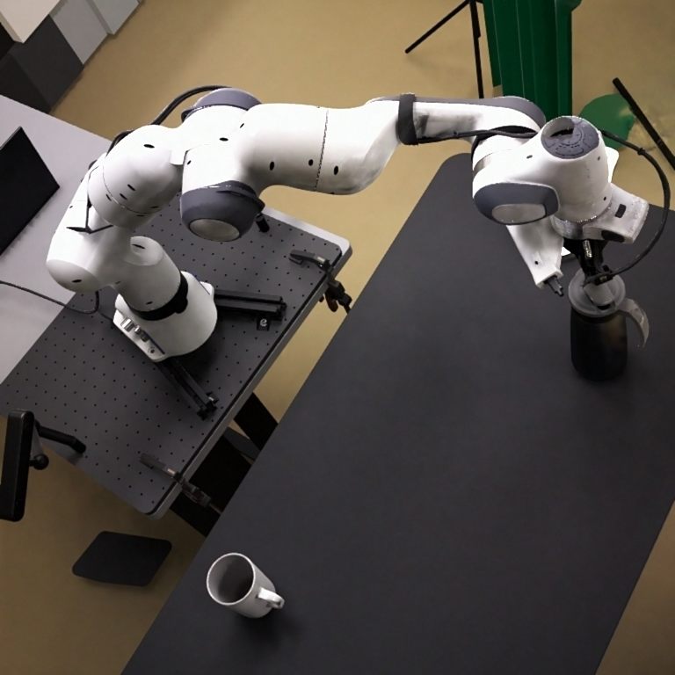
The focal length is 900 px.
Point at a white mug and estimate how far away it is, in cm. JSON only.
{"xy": [233, 581], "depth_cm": 155.3}
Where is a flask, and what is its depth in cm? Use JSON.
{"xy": [601, 358], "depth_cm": 152.0}
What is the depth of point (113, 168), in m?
1.265
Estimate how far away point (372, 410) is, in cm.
169.0
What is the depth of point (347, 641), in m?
1.493
